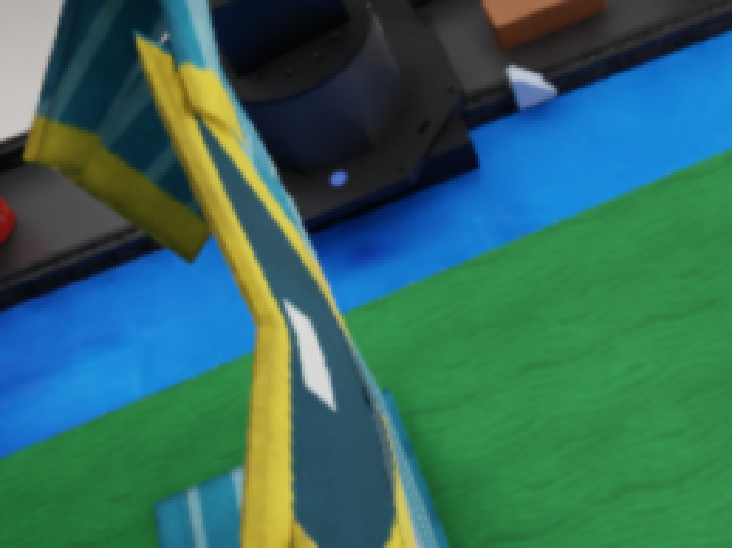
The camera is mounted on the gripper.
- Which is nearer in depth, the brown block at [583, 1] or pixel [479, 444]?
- pixel [479, 444]
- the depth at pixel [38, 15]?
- about 41.3in
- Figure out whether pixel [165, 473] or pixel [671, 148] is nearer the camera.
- pixel [165, 473]
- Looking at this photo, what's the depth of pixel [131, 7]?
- about 11.7in
